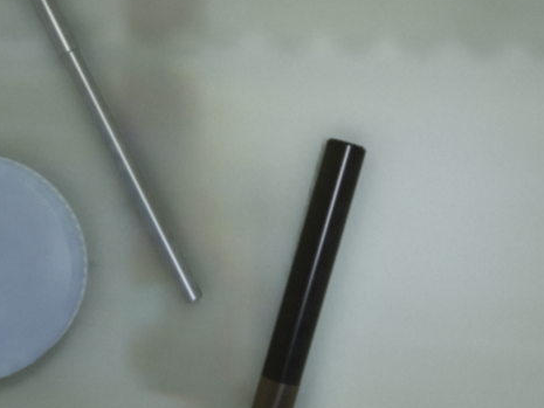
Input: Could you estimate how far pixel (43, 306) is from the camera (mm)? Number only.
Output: 337
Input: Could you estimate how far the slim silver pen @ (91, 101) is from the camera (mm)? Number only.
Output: 356
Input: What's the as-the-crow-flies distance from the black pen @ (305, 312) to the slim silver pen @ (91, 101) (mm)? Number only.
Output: 107
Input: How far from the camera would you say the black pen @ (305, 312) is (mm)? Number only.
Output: 353
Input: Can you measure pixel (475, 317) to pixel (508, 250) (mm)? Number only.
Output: 28
